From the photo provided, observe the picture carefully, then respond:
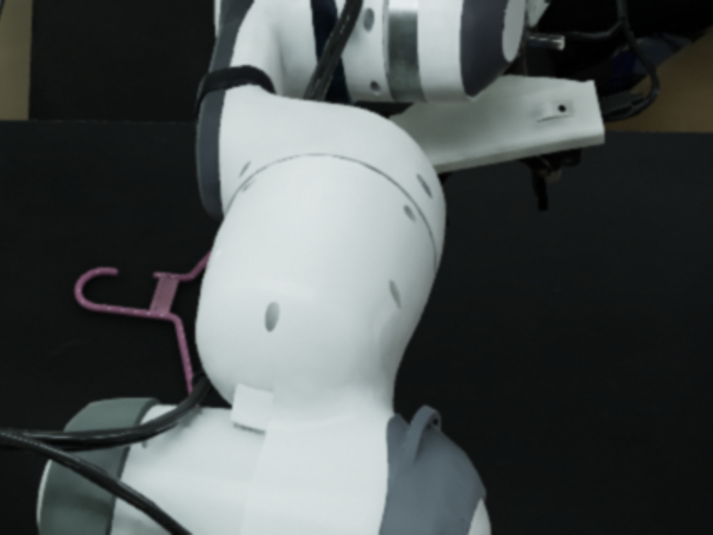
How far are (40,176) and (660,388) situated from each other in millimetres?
653

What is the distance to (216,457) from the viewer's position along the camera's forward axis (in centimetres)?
106.6

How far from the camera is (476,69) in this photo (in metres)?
1.343

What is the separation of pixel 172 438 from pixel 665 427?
1040mm

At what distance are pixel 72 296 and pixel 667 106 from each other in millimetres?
867

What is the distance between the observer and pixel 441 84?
1344mm

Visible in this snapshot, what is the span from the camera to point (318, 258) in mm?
1071

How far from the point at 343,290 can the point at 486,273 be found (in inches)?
43.92

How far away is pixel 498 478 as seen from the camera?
2.015m

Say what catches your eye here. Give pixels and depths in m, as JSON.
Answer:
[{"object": "pink hanger", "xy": [159, 308], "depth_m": 2.146}]

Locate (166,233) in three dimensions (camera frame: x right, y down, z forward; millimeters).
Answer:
(-185, -33, 2217)

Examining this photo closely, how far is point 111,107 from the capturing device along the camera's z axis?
8.544ft

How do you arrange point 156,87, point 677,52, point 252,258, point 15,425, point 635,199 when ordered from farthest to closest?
point 677,52, point 156,87, point 635,199, point 15,425, point 252,258

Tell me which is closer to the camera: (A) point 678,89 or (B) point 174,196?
(B) point 174,196

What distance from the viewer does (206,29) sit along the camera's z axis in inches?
100.76

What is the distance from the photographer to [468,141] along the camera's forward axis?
1.447 metres

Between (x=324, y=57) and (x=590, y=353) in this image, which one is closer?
(x=324, y=57)

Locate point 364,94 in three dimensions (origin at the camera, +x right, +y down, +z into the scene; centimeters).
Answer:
(0.5, -10.3, 136.7)
